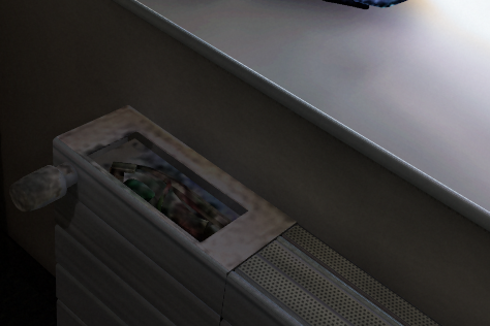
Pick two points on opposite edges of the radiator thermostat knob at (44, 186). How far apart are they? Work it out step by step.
Real size ~ 4.3 cm
Opposite edges: (36, 170), (52, 201)
Apparent size = sqrt((52 - 36)**2 + (201 - 170)**2) = 35 px
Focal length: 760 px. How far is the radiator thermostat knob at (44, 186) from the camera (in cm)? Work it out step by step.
Depth = focal length * real size / apparent size = 760 * 4.3 / 35 = 93.4 cm
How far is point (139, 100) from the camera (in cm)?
104.2
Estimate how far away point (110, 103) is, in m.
1.089
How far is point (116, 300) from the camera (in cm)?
99.4
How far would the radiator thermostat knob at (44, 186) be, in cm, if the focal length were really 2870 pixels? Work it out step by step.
Depth = focal length * real size / apparent size = 2870 * 4.3 / 35 = 352.6 cm
